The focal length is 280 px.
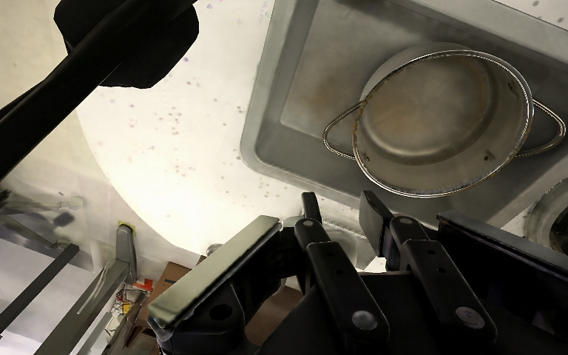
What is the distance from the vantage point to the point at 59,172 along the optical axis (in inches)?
48.81

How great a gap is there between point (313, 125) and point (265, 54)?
4.59 inches

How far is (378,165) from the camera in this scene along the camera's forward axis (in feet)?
0.933

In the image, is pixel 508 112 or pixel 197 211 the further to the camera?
pixel 197 211

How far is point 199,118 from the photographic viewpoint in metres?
0.258

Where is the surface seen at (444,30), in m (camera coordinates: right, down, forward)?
(0.134, -0.122, 0.237)

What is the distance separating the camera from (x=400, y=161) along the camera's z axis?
0.304m

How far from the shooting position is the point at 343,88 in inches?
11.10

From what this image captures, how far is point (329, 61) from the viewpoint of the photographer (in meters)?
0.270

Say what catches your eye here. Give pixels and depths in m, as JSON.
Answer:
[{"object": "silver pot", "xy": [458, 92], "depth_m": 0.262}]

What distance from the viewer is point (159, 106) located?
259 mm

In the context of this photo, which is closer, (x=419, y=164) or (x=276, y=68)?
(x=276, y=68)

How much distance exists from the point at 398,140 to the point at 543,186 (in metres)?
0.123

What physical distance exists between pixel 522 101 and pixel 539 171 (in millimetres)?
63

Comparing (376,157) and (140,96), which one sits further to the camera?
(376,157)

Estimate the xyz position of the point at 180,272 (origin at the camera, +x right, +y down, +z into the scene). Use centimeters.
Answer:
(-53.9, 49.3, 147.4)

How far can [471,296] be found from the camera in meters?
0.075
